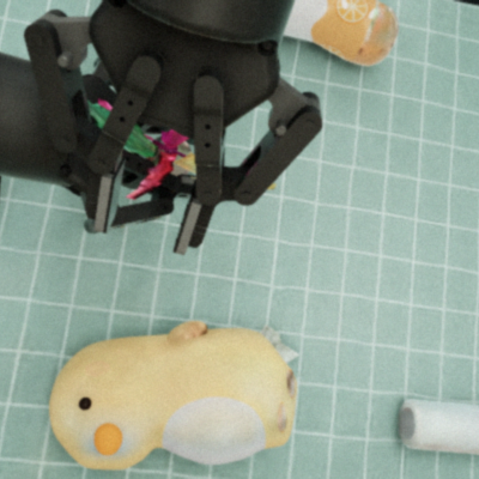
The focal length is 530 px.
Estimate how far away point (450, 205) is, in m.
0.60
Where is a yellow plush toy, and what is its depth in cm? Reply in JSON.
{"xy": [169, 395], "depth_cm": 42.7}
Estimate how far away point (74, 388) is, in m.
0.42
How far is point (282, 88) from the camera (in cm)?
23.8
